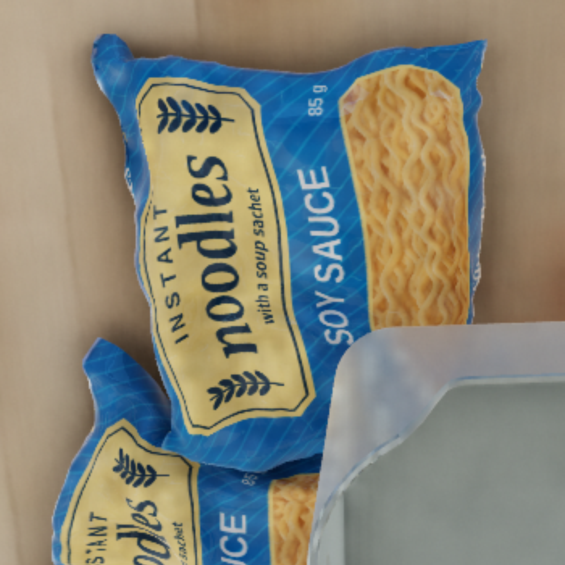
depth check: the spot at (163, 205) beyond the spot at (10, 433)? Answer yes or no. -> No
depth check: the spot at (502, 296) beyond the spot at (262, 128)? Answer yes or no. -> Yes
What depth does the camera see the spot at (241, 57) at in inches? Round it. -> 13
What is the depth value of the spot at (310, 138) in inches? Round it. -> 12
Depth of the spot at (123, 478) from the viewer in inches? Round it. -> 13
